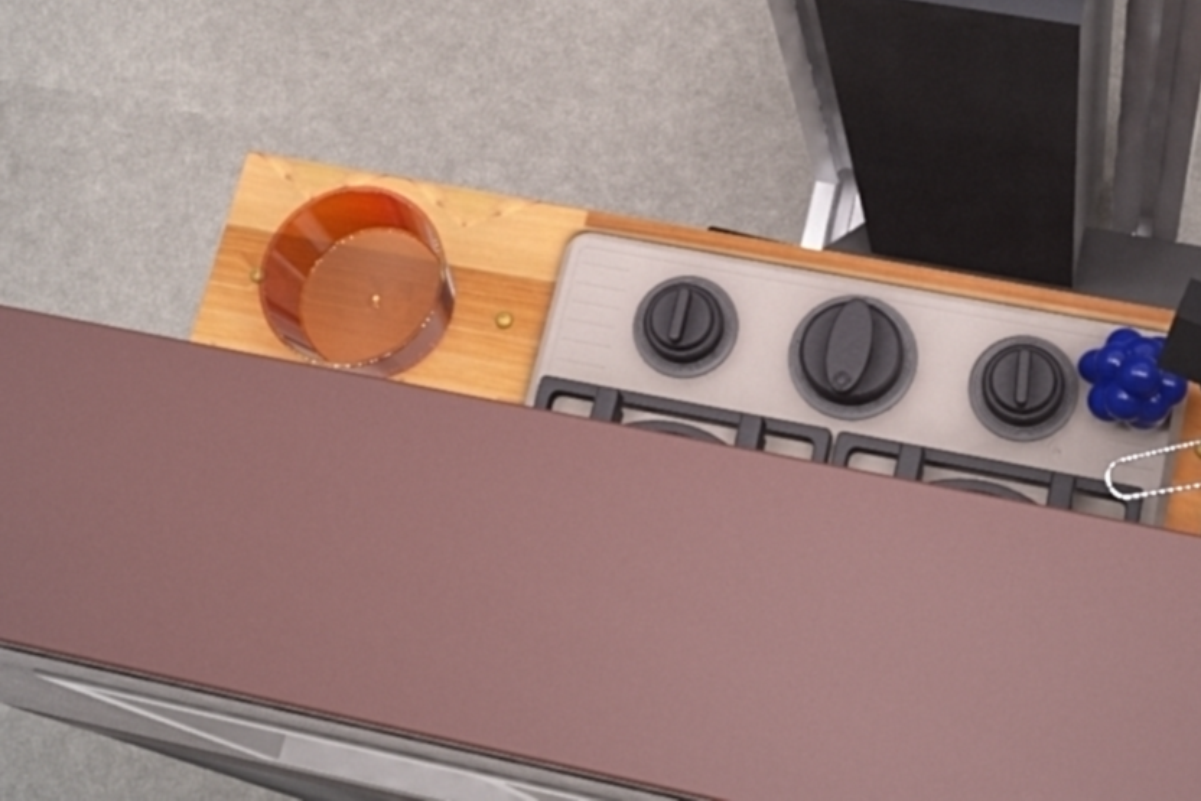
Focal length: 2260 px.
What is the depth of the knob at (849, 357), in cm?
108.6
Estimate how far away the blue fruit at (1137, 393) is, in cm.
106.5
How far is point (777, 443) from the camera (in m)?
1.080
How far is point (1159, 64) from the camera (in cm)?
131.1
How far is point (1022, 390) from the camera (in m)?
1.049
